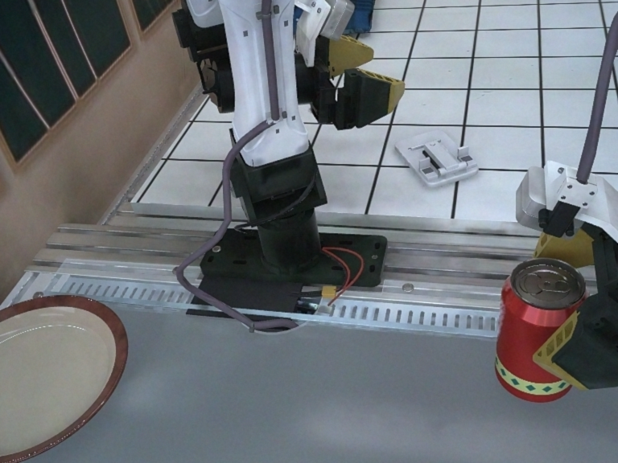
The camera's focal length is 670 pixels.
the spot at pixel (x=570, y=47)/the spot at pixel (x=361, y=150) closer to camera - The spot at pixel (x=361, y=150).
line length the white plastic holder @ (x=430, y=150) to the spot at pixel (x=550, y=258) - 0.33 metres.
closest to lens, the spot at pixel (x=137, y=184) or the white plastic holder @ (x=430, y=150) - The white plastic holder @ (x=430, y=150).
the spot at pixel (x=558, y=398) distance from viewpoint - 0.55 metres.
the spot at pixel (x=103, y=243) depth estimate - 0.81 metres.
